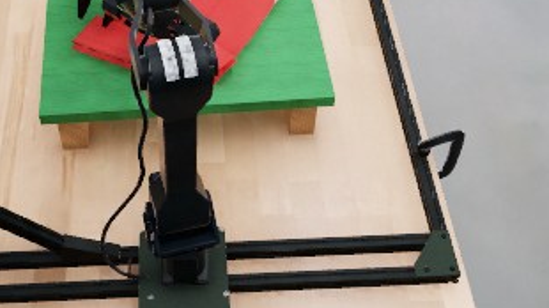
sensor-to-board at pixel (x=301, y=71) distance	127 centimetres.
depth reading for the spot at pixel (x=75, y=184)	123 centimetres.
lens-to-spot at pixel (x=516, y=186) distance	225 centimetres.
Euclidean the board at pixel (x=301, y=71)–the spot at pixel (x=443, y=66)	136 centimetres.
farther one between the spot at pixel (x=64, y=96) and the spot at pixel (x=443, y=66)	The spot at pixel (x=443, y=66).
estimated depth of the spot at pixel (x=38, y=91)	136 centimetres.
